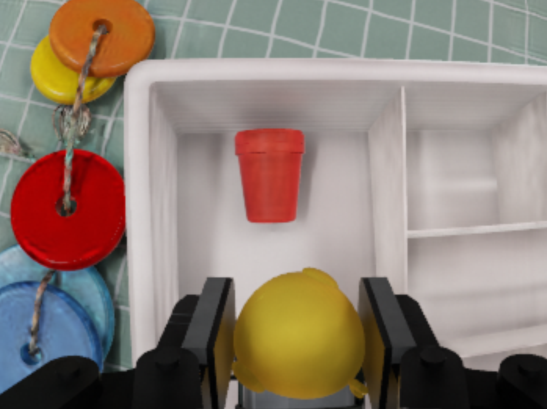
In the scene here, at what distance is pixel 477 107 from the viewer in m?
0.185

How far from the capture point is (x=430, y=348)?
94 millimetres

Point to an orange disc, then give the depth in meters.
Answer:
(72,50), 0.359 meters

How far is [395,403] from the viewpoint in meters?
0.095

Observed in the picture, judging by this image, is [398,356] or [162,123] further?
[162,123]

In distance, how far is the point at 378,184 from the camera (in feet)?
0.653

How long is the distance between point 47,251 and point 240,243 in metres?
0.215

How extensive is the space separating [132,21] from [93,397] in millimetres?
360

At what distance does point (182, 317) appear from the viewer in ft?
0.396

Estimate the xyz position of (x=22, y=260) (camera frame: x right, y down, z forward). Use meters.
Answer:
(-0.193, 0.047, 0.367)

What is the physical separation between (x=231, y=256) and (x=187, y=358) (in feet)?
0.353

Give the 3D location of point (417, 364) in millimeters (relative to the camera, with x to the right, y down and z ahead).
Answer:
(27, 30, 92)

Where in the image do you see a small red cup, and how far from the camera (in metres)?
(265, 168), 0.185 metres

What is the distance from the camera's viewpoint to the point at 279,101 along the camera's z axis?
17.5 cm

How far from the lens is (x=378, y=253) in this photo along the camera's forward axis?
202mm

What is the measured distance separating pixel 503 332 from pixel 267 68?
0.148m

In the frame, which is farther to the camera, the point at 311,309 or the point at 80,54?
the point at 80,54

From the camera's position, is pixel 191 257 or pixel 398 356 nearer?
pixel 398 356

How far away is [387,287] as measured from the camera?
4.95 inches
